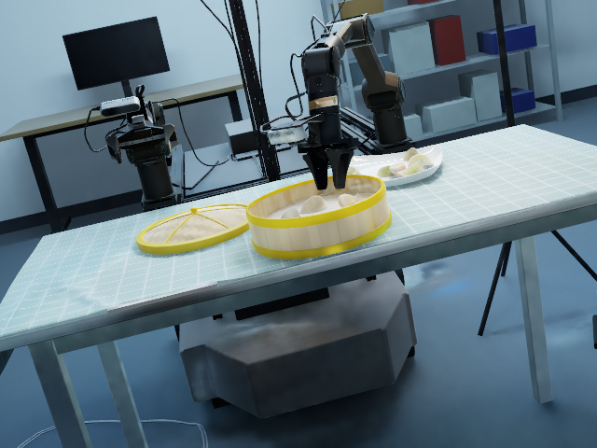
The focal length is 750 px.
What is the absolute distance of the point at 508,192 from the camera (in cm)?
137.6

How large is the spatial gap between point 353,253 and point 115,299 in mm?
405

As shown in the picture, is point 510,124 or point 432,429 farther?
point 510,124

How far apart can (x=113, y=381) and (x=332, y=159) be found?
2.770 feet

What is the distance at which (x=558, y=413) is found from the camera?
6.437 ft

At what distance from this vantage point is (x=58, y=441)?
2355mm

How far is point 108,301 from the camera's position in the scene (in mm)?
1250

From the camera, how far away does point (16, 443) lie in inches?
94.41

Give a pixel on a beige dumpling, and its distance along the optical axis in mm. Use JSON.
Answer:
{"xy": [311, 206], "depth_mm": 1407}

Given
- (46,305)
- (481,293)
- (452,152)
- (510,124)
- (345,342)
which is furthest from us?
(481,293)

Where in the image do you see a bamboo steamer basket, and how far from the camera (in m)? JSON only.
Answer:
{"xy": [344, 228], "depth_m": 1.245}

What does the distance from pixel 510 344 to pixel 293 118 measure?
1.276 m

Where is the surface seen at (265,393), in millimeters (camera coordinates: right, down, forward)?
(-92, 469, 2071)

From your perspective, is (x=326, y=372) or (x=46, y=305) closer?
(x=46, y=305)

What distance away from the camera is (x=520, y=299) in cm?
264.4

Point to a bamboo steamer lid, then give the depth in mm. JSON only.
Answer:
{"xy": [164, 231], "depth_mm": 1494}

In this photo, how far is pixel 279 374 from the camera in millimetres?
2063

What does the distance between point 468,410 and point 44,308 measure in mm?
1249

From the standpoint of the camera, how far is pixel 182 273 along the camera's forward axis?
4.317ft

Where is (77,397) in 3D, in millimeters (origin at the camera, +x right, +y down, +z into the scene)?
(-770, 604, 2621)
